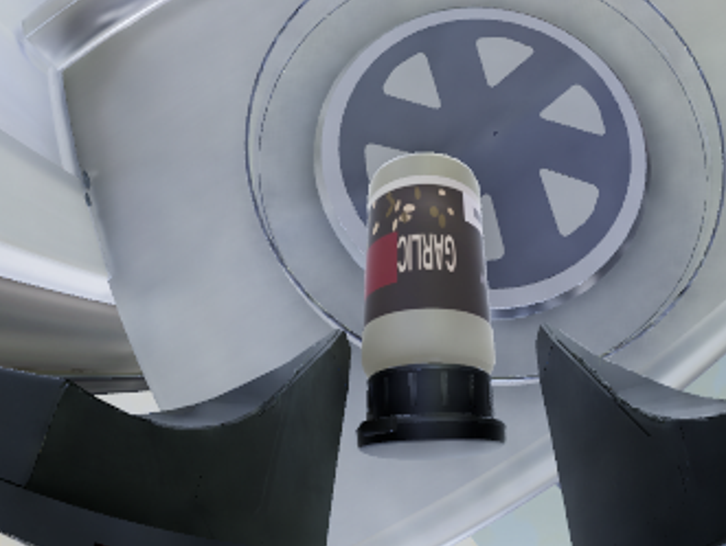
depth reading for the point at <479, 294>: 15 cm
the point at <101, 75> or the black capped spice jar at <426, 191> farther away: the point at <101, 75>
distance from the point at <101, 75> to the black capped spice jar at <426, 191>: 22 cm
